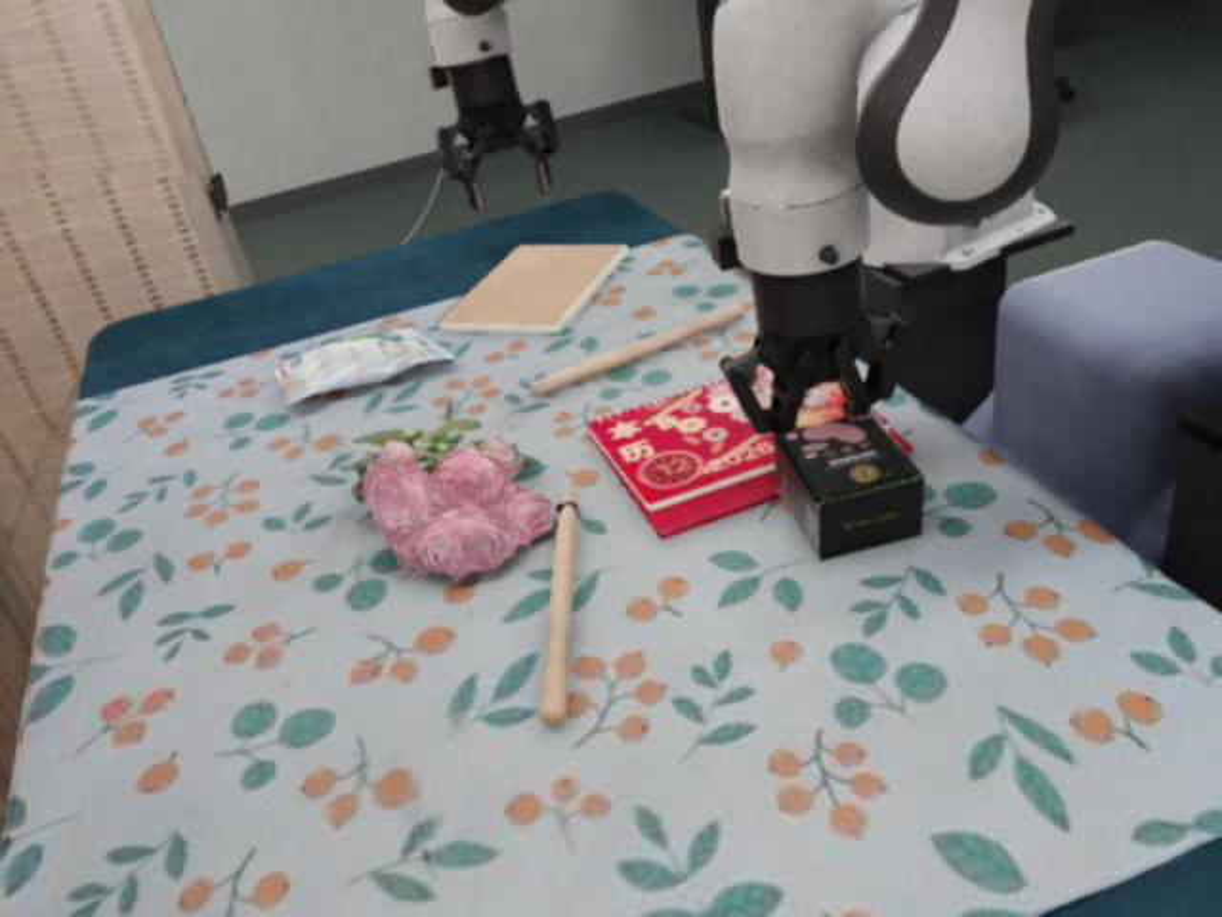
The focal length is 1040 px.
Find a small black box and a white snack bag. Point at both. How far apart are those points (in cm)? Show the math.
Small black box: pixel (823, 474), depth ≈ 70.5 cm
White snack bag: pixel (302, 381), depth ≈ 103.4 cm
Gap in the image plane ≈ 46.1 cm
Depth gap = 103.4 - 70.5 = 32.9 cm
Total distance = √(gap in the image plane² + depth gap²) = √(46.1² + 32.9²) = 56.6 cm
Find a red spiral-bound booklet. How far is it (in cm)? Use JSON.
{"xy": [688, 459], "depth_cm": 82.2}
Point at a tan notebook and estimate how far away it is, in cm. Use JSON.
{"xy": [571, 272], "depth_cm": 118.9}
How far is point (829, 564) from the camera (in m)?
0.71
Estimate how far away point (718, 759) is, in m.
0.58
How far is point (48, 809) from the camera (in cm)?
63.1
